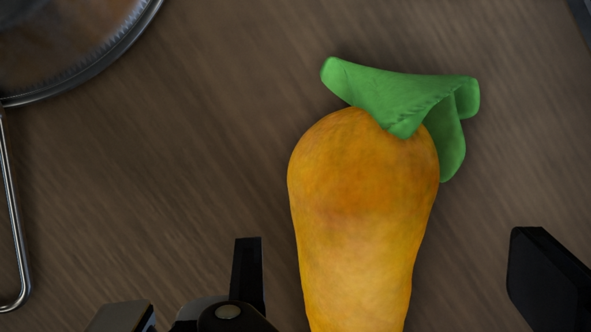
Does the point at <345, 22> or the yellow-orange carrot @ <378, 155> sit farther from the camera?

point at <345, 22>

Does the point at <553, 20> or the point at <426, 324> sit farther from the camera?

point at <426, 324>

Does the point at <393, 187> or the point at <523, 48> sit farther from the camera?

point at <523, 48>

Please give distance of the yellow-orange carrot @ <378, 155> from the point at <42, 293>. (Unit: mm) Just the number.

125

